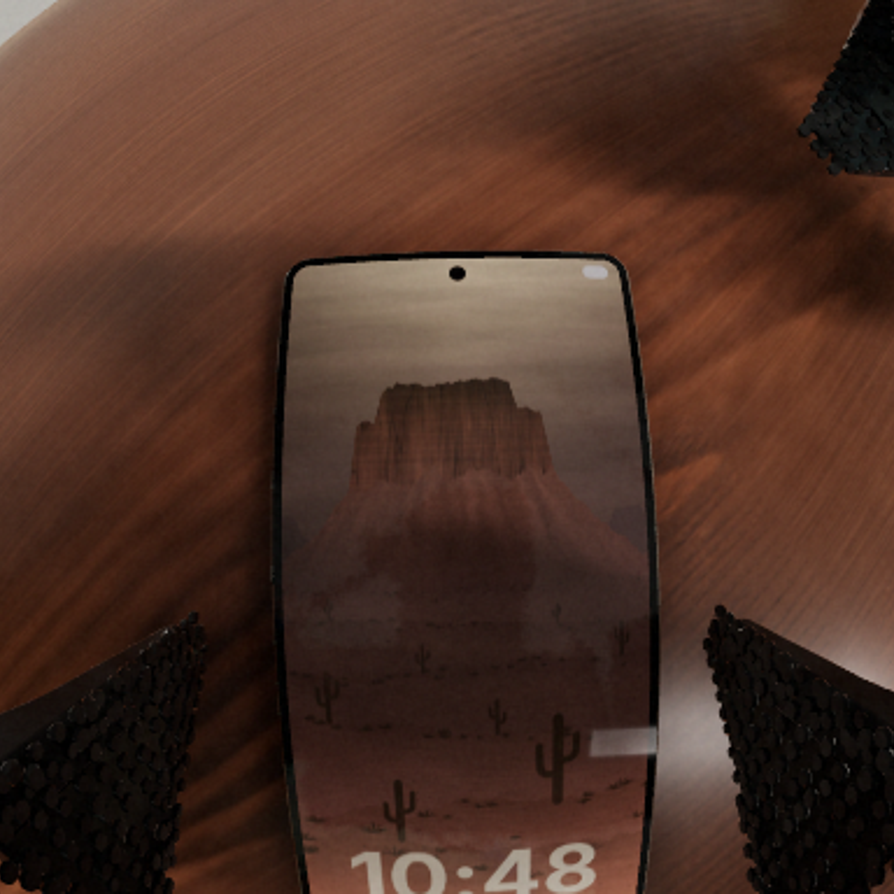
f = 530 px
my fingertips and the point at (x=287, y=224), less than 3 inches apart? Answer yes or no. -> No
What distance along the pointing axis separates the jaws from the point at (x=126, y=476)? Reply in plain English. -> Estimated 1.1 inches.
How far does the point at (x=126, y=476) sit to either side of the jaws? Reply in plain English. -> I'd say 3.1 inches to the left.
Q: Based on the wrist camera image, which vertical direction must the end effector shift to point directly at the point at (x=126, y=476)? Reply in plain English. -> Up, in the camera frame.
